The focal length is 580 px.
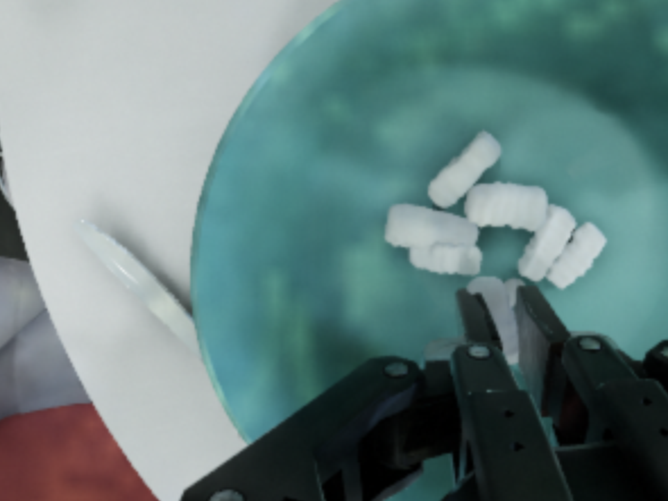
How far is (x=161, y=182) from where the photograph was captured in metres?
0.202

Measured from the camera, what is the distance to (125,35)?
0.186 m

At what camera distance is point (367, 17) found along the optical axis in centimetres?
12.9

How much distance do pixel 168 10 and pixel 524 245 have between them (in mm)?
148

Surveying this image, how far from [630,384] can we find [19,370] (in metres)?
0.503

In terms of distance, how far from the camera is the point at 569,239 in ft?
0.629

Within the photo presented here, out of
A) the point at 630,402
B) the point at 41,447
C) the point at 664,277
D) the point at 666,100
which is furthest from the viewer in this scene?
the point at 41,447

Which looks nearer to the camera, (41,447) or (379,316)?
(379,316)

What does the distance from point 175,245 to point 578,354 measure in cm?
14.8

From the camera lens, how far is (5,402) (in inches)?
16.99

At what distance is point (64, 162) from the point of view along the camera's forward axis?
0.665ft

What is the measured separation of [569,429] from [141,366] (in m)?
0.171

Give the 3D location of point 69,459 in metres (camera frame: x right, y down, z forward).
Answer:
(-0.214, 0.164, 0.410)

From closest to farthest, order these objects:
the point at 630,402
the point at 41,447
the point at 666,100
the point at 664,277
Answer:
the point at 630,402, the point at 666,100, the point at 664,277, the point at 41,447

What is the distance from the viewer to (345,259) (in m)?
0.197

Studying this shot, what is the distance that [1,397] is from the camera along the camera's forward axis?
1.412 ft

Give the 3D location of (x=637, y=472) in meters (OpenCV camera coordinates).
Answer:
(0.047, 0.034, 0.077)

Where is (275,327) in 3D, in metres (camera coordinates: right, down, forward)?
(-0.018, 0.024, 0.178)

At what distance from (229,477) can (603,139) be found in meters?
0.158

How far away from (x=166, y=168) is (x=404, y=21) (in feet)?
0.333

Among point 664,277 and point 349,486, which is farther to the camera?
point 664,277

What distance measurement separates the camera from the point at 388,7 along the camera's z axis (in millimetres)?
129
